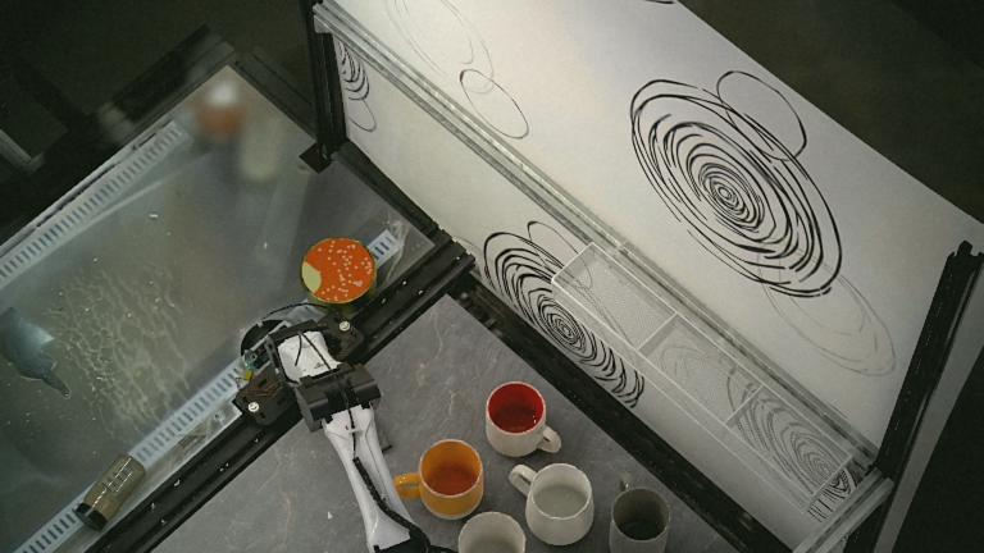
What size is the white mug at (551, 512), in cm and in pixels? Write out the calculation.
Physical span ≈ 11.2 cm
Edge pixels: (550, 464), (552, 543)
Apparent span = √((552 - 550)² + (543 - 464)²) = 79 px
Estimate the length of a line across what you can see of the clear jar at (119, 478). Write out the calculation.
Physical span ≈ 5.8 cm
Edge pixels: (110, 492), (135, 459)
Apparent span = √((135 - 110)² + (492 - 459)²) = 41 px
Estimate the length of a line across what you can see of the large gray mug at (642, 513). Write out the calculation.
Physical span ≈ 8.1 cm
Edge pixels: (611, 513), (671, 513)
Apparent span = 671 - 611 = 60 px
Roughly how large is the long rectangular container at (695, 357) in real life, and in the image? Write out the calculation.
Physical span ≈ 44.4 cm
Edge pixels: (569, 262), (828, 485)
Apparent span = √((828 - 569)² + (485 - 262)²) = 342 px
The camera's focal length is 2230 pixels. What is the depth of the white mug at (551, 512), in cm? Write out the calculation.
Distance = focal length · physical span / apparent span = 2230 · 11.2 / 79 = 316.2 cm
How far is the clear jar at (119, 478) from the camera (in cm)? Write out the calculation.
Distance = focal length · physical span / apparent span = 2230 · 5.8 / 41 = 315.5 cm
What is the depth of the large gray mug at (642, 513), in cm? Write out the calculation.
Distance = focal length · physical span / apparent span = 2230 · 8.1 / 60 = 301.1 cm
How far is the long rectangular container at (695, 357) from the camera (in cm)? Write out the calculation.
Distance = focal length · physical span / apparent span = 2230 · 44.4 / 342 = 289.5 cm
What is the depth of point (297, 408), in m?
3.21
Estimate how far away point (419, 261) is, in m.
3.33
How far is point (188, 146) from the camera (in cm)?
342.1
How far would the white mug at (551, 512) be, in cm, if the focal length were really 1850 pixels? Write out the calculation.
Distance = focal length · physical span / apparent span = 1850 · 11.2 / 79 = 262.3 cm
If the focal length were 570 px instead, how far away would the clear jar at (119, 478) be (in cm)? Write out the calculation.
Distance = focal length · physical span / apparent span = 570 · 5.8 / 41 = 80.6 cm
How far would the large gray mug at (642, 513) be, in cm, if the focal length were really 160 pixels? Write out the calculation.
Distance = focal length · physical span / apparent span = 160 · 8.1 / 60 = 21.6 cm
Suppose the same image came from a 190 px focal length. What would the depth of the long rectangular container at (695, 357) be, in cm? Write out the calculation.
Distance = focal length · physical span / apparent span = 190 · 44.4 / 342 = 24.7 cm
